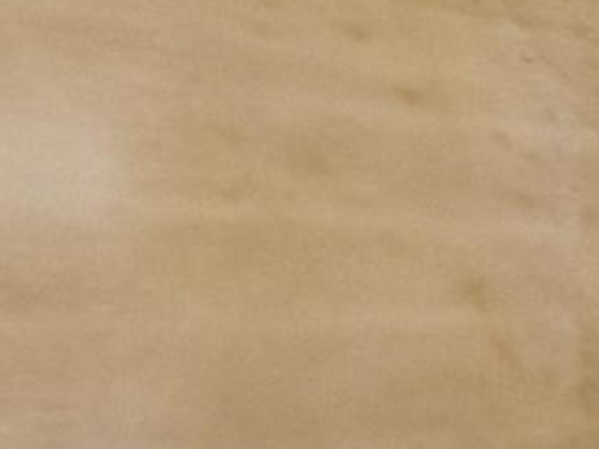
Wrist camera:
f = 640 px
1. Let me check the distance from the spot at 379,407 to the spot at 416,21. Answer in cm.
19.4
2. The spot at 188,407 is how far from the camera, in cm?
19.7
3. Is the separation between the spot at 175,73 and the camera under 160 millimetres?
No.
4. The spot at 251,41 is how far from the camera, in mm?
269
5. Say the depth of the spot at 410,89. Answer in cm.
31.1
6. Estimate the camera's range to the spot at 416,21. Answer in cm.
33.4
